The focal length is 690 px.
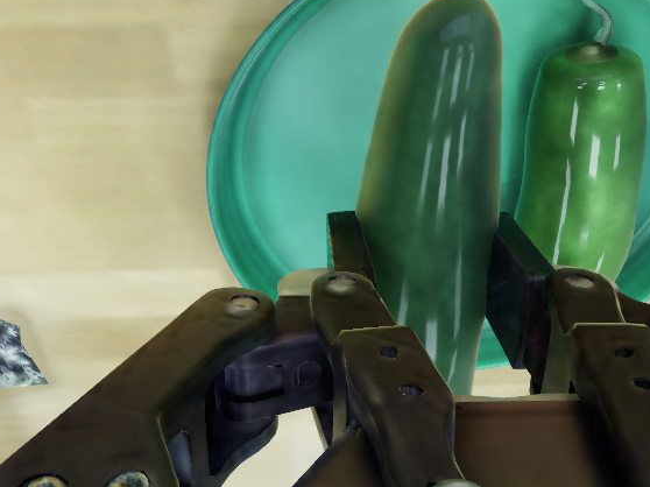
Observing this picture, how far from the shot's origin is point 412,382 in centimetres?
9.2

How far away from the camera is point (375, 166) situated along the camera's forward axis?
5.98 inches

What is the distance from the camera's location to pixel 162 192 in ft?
0.868

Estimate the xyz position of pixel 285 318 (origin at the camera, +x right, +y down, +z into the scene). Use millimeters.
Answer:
(-7, 14, 127)

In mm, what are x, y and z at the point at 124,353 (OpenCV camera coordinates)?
(-93, 51, 320)

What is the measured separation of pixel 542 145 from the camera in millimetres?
223

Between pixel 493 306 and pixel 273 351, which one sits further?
pixel 493 306

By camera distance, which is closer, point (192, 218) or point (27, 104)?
point (27, 104)

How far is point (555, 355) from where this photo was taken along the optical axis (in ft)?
0.391

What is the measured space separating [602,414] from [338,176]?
0.584 ft

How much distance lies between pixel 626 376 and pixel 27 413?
0.321 metres

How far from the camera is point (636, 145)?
216 millimetres

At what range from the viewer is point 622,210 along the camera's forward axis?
22.9 centimetres

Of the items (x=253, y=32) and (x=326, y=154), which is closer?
(x=253, y=32)

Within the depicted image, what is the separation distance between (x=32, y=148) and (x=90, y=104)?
1.19 inches

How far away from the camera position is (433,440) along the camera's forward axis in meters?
0.083

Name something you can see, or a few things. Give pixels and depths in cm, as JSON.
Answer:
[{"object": "green vegetable", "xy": [598, 149], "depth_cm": 21.4}]

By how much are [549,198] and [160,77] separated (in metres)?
0.138
